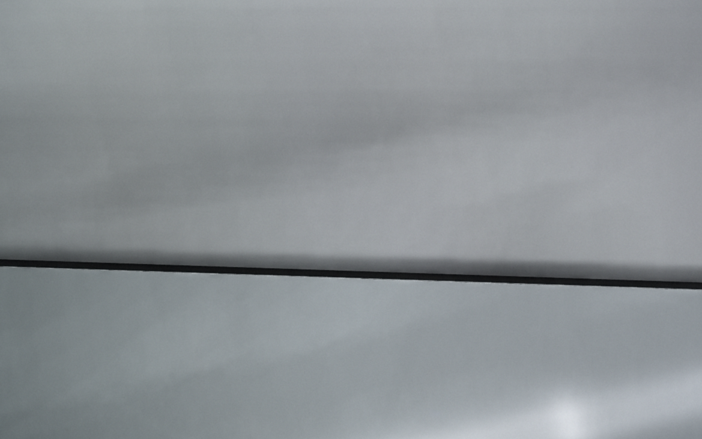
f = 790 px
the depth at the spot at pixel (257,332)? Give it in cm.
13.5 centimetres.
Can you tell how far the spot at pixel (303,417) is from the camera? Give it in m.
0.138 metres.
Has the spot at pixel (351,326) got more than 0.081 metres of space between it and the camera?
Yes.
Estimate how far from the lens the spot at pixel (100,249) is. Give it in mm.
That's 139 millimetres.
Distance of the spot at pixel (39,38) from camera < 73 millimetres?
No.
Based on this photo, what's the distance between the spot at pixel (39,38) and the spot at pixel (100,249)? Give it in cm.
3.7 centimetres
